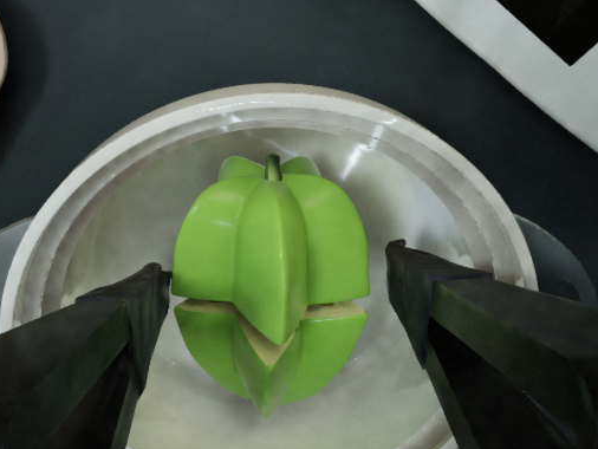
distance camera the green toy star fruit at (252, 256)
Answer in a sentence.

Relative to the camera, the green toy star fruit at (252, 256) sits at a depth of 12.9 cm.

does the camera sit more than 40 cm from point (585, 210)
(Y/N)

N.

The green toy star fruit at (252, 256) is how far from point (267, 122)? Answer in a sentence.

Point (267, 122) and the green toy star fruit at (252, 256) are 3.1 cm apart.

How far into the scene is point (244, 266), counting from the camera? Answer in a sentence.

Point (244, 266) has a depth from the camera of 13.3 cm.

Quick one: depth of point (188, 160)? Answer in a sentence.

The estimated depth of point (188, 160) from the camera is 16.1 cm.

What depth does the camera see point (247, 182) at? Answer in a sentence.

Relative to the camera, point (247, 182) sits at a depth of 13.5 cm.

does point (301, 98) sit closer to the lens than point (372, 382) does
(Y/N)

Y.

Give the depth of point (267, 122) relative to the camera. Answer in a sentence.

The camera is separated from point (267, 122) by 11.7 cm.

